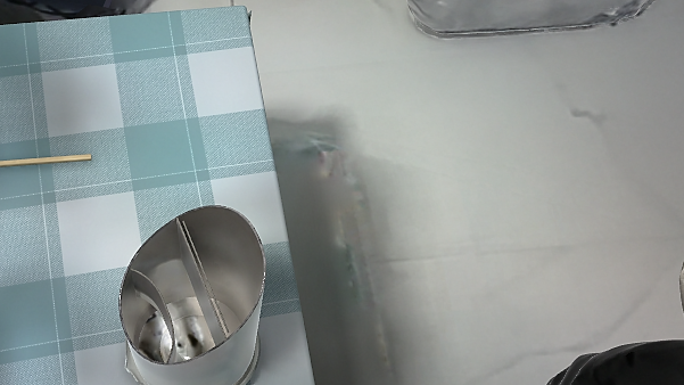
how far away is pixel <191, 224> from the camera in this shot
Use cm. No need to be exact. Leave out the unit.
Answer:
82
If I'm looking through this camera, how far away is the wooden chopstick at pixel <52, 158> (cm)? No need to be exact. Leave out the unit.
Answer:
98
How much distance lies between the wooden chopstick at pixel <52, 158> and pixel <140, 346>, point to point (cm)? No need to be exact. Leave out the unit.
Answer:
21
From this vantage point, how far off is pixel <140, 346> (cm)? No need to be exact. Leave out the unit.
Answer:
90
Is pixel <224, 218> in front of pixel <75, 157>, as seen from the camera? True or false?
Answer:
true
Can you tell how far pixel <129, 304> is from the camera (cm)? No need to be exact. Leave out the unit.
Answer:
86
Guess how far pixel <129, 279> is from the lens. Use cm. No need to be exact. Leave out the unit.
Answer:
83
